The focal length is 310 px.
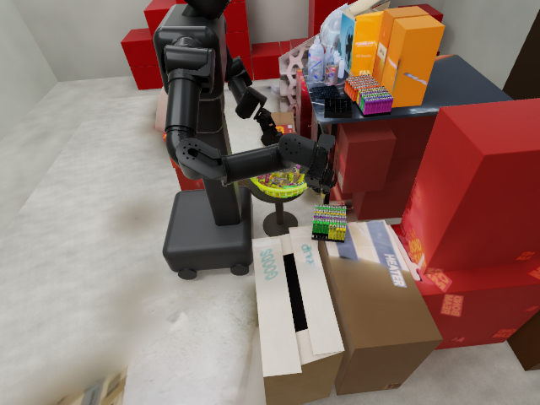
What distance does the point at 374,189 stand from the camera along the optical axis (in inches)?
64.70

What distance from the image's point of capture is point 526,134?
0.755 m

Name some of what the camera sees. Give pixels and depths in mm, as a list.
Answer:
- orange product box (388,20): 1346 mm
- brown carton (307,315): 997 mm

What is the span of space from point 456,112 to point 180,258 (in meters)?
1.306

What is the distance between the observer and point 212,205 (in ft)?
4.973

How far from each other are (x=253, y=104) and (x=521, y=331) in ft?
4.851

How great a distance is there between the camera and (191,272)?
64.51 inches

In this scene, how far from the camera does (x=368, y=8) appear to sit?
1.601 meters

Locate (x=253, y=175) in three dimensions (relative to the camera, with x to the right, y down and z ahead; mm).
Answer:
(-45, -72, 842)

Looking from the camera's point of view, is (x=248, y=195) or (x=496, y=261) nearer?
(x=496, y=261)

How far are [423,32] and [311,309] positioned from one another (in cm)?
111.1

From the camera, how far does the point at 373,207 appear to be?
6.015 ft

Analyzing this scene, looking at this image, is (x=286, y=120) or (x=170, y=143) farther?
(x=286, y=120)

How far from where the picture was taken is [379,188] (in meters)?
1.641

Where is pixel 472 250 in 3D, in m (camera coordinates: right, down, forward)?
(0.645, 0.152, 0.987)

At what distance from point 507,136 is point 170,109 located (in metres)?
0.849

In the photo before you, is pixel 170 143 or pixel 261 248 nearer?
pixel 170 143

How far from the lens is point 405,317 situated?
37.60 inches
